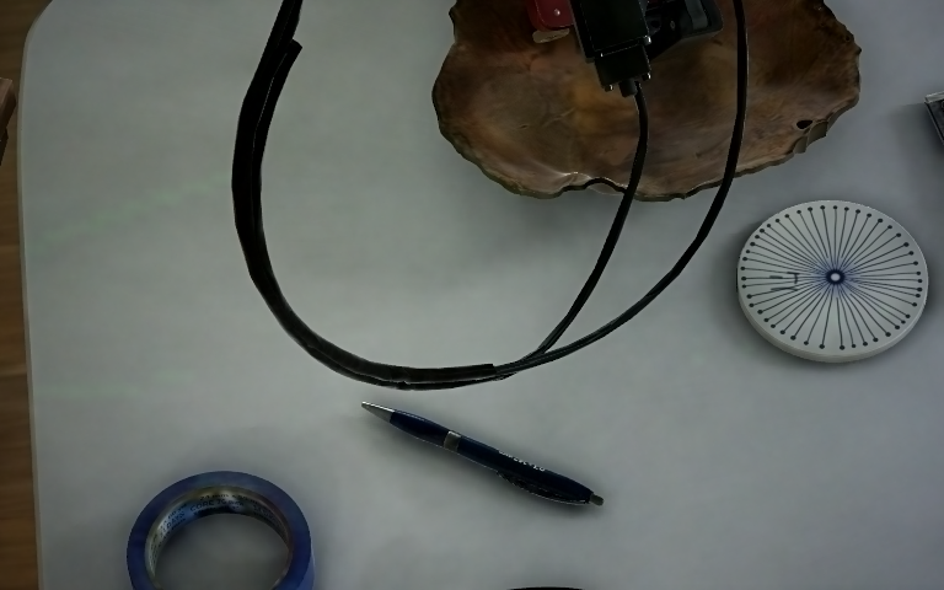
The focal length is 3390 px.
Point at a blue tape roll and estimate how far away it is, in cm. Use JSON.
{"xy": [248, 502], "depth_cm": 177.4}
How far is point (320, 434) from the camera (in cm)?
181.6
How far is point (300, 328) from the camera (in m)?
1.516
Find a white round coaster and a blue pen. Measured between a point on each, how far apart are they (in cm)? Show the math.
White round coaster: pixel (849, 261), depth ~ 185.5 cm
Blue pen: pixel (433, 429), depth ~ 180.1 cm
Gap across the image ~ 24.5 cm
Depth gap = 185.5 - 180.1 = 5.4 cm
Distance = sqrt(gap across the image**2 + depth gap**2) = sqrt(24.5**2 + 5.4**2) = 25.1 cm
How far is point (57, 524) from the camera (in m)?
1.791
